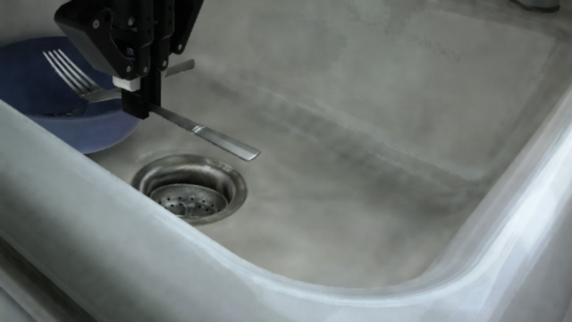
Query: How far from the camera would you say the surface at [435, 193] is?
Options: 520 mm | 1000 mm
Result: 520 mm
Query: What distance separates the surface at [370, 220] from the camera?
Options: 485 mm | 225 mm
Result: 485 mm
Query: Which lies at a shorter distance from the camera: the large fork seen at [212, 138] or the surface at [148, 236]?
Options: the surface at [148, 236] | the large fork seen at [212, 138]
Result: the surface at [148, 236]
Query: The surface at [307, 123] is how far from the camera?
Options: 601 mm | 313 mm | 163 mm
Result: 601 mm
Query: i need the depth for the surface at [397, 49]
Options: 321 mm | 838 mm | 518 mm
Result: 518 mm
